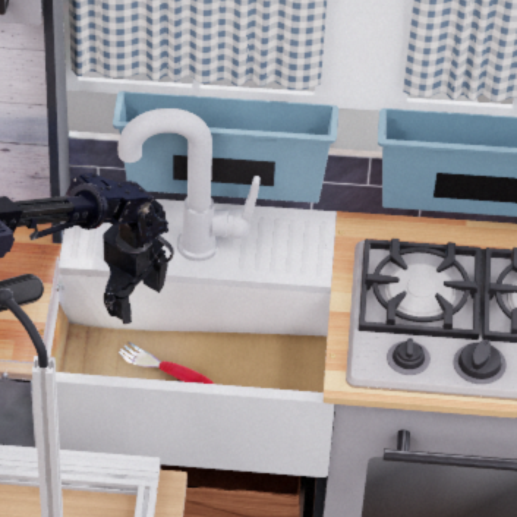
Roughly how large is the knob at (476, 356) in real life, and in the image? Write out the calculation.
Real span ≈ 4.7 cm
Edge pixels: (467, 345), (493, 376)
Apparent span = sqrt((493 - 467)^2 + (376 - 345)^2) = 40 px
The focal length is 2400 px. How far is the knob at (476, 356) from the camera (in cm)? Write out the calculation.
Depth = focal length * real span / apparent span = 2400 * 4.7 / 40 = 282.0 cm
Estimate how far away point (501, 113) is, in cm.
270.0
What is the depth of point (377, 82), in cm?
268.7
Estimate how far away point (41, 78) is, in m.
2.695
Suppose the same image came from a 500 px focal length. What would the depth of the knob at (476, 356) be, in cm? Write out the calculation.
Depth = focal length * real span / apparent span = 500 * 4.7 / 40 = 58.8 cm
